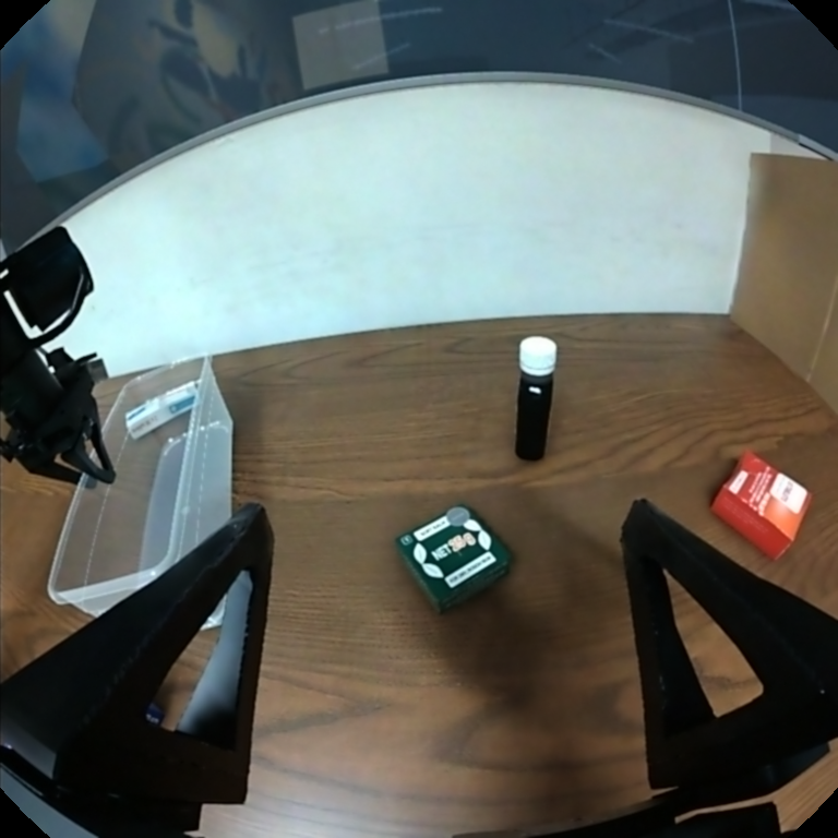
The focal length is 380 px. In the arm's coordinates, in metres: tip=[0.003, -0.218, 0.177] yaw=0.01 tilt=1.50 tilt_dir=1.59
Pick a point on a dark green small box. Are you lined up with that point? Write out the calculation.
Dark green small box: at (458, 553)
Spot straight below the gripper: (467, 680)
Offset right in the image ≈ 0.001 m
Offset up in the image ≈ 0.087 m
Image right, in the arm's axes = (cos(yaw), sin(yaw)) = (cos(0.01), sin(0.01)) = (1.000, 0.010)
Image up, in the arm's axes = (-sin(yaw), cos(yaw)) = (-0.010, 1.000)
Move = offset right × image right + offset up × image up = 0.001 × (1.000, 0.010) + 0.087 × (-0.010, 1.000) = (0.000, 0.087) m
Target = tip + move = (0.003, -0.218) + (0.000, 0.087) = (0.003, -0.131) m
Length of the move = √(0.000² + 0.087²) = 0.087 m
Lined up (within 0.02 m)? 0.087 ≥ 0.02, so no
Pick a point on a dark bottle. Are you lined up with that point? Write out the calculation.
Dark bottle: at (536, 429)
Spot straight below the gripper: (467, 680)
Offset right in the image ≈ 0.077 m
Offset up in the image ≈ 0.190 m
Image right, in the arm's axes = (cos(yaw), sin(yaw)) = (cos(0.01), sin(0.01)) = (1.000, 0.010)
Image up, in the arm's axes = (-sin(yaw), cos(yaw)) = (-0.010, 1.000)
Move = offset right × image right + offset up × image up = 0.077 × (1.000, 0.010) + 0.190 × (-0.010, 1.000) = (0.075, 0.191) m
Target = tip + move = (0.003, -0.218) + (0.075, 0.191) = (0.078, -0.027) m
Length of the move = √(0.075² + 0.191²) = 0.205 m
Lined up (within 0.02 m)? 0.205 ≥ 0.02, so no
